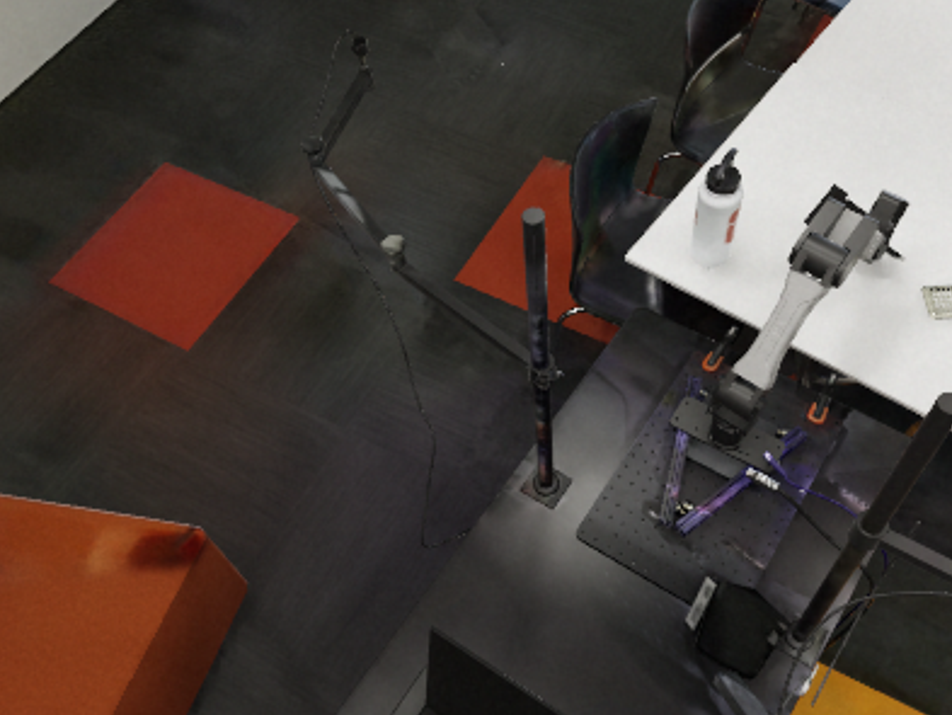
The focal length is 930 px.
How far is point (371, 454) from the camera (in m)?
2.687
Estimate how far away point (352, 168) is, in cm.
329.6
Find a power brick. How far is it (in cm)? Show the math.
Pixel: (732, 611)
Edges: (692, 605), (774, 646)
Size in the image = √((774 - 692)² + (646 - 605)²) = 92 px
True size ≈ 14.0 cm
Depth = focal length × true size / size in the image = 930 × 14.0 / 92 = 141.5 cm
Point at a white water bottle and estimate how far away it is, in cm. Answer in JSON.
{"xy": [715, 216], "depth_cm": 190.6}
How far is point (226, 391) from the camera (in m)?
2.840
